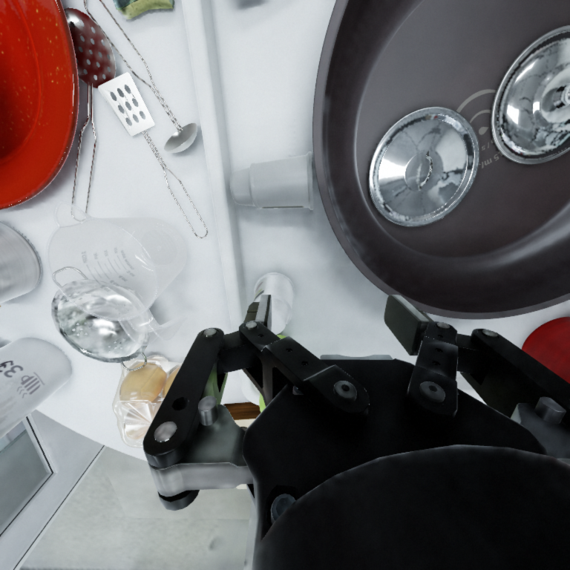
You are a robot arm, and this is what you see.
In the wrist view, how should the gripper be shifted to sit in line with the clear measuring jug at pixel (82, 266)?
left: 20.5 cm and up: 1.3 cm
How far is the white container at pixel (272, 286) from where the fingertips are?
7.7 cm
Relative to the gripper, how far over to the left or right is the small skimmer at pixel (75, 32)?
left: 19.4 cm
How far left/right, up/down and in/out from the fingertips is the point at (472, 145)?
right: 13.6 cm, up: 11.0 cm and forward: 8.5 cm
Wrist camera view: which way, up or down, to aim the gripper at the container at pixel (295, 173)?
up
Find the left/right offset of the container at pixel (295, 173) relative to the tips of the gripper.
left: 2.1 cm
Is the target, the point at (47, 57), left or right of where the fingers are?
left
